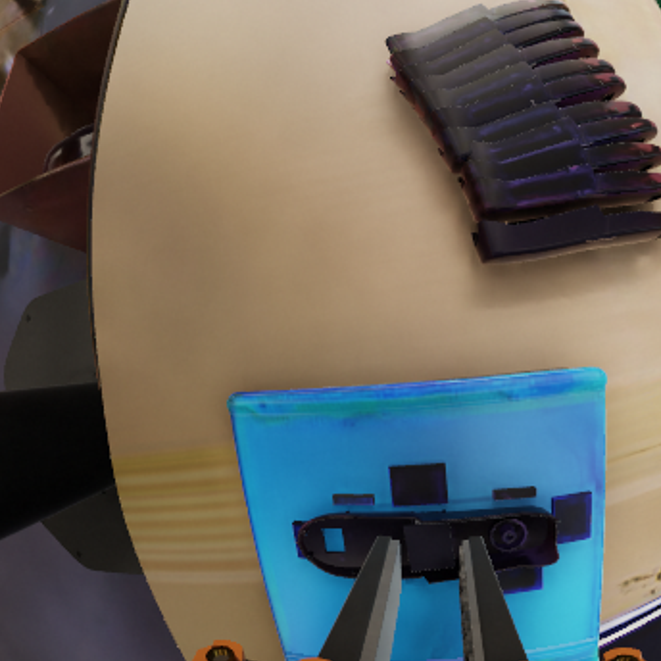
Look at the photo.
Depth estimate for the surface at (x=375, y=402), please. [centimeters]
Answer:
15.5 cm
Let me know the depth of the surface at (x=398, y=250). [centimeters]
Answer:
17.8 cm
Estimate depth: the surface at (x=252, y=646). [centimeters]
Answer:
18.6 cm
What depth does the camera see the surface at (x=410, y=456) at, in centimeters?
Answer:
15.4 cm
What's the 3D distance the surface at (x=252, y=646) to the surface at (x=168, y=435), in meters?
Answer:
0.122 m
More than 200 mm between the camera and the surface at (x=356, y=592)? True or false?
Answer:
false
